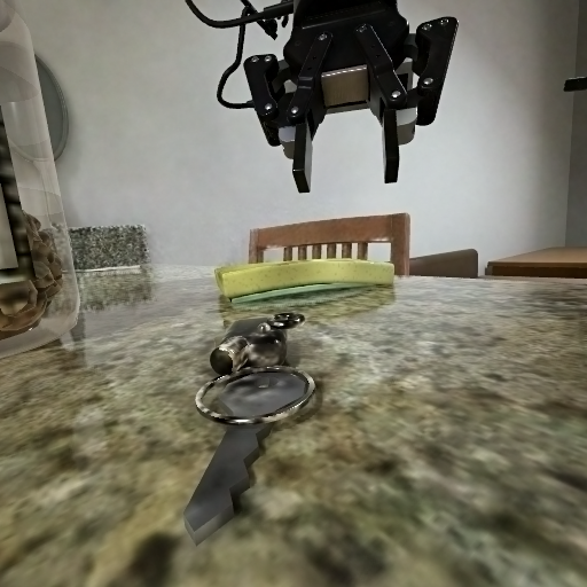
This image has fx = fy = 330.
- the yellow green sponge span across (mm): 20
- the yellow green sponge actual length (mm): 113
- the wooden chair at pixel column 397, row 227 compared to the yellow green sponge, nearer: yellow green sponge
